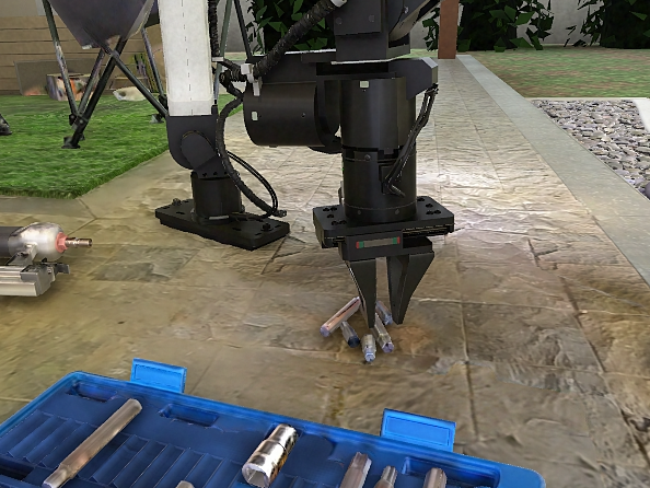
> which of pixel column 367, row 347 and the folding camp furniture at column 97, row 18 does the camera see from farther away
folding camp furniture at column 97, row 18
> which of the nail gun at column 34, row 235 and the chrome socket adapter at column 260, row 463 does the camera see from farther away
nail gun
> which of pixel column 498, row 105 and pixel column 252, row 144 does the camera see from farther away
pixel column 498, row 105
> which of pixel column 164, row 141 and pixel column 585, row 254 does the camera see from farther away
pixel column 164, row 141
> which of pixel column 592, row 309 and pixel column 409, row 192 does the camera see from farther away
pixel column 592, row 309
